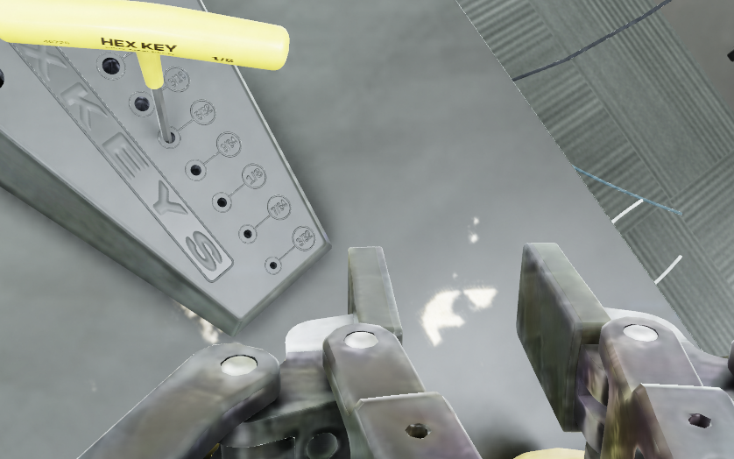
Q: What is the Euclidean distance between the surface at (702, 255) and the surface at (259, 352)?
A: 135.6 centimetres
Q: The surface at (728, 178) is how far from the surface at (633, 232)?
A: 23.5 centimetres
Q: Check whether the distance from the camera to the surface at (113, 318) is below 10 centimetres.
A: nope
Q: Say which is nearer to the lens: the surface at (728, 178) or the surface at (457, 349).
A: the surface at (457, 349)
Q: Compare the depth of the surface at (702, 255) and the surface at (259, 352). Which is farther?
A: the surface at (702, 255)
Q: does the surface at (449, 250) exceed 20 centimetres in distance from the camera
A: yep
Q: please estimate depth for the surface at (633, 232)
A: 132.2 centimetres
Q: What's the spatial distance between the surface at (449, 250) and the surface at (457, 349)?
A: 4.5 centimetres
